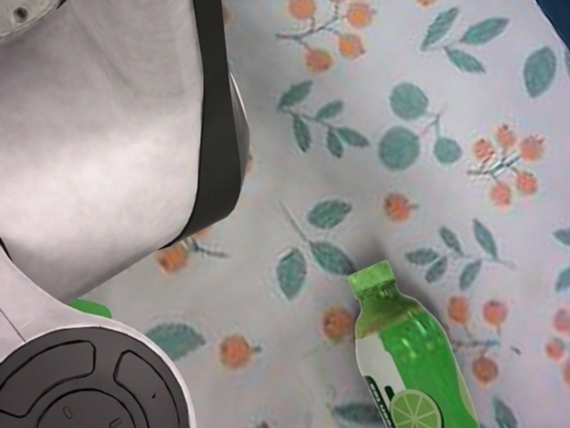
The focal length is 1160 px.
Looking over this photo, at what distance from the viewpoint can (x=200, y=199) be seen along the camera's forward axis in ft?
1.391

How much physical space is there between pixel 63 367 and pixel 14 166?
7.7 cm

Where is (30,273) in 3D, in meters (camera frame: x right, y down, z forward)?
(-0.086, 0.020, 0.393)

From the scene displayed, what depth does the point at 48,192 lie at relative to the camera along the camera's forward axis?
0.389m

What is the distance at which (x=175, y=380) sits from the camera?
0.362 meters

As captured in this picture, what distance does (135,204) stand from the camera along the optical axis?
407 millimetres

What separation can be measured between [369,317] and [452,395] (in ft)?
0.243

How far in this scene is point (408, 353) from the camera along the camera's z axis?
75.8 cm

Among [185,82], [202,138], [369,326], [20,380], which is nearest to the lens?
[20,380]

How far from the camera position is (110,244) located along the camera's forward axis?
40.9cm

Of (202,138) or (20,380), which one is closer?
(20,380)

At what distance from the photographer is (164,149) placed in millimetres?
402

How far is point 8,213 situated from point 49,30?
7.2cm

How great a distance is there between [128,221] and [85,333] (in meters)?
0.067

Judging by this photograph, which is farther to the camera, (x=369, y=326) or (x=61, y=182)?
(x=369, y=326)

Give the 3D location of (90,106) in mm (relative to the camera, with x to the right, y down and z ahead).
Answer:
(-67, -37, 396)

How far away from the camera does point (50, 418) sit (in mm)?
342
